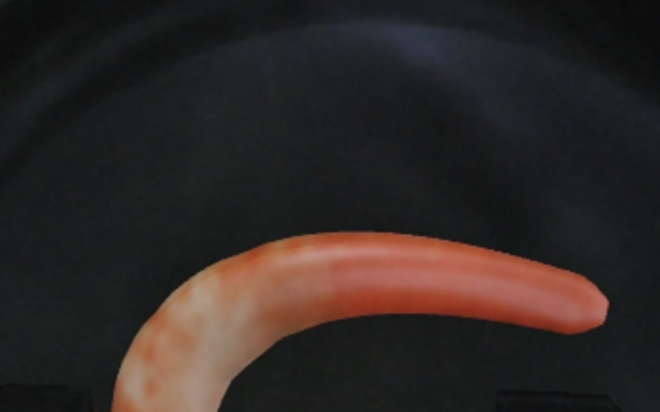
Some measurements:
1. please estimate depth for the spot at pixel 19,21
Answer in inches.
6.4 inches
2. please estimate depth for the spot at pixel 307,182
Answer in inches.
6.8 inches
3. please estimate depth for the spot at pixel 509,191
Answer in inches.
6.6 inches
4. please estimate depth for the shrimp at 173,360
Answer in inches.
4.4 inches
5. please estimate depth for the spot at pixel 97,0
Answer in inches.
6.7 inches
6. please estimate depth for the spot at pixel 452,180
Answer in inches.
6.7 inches
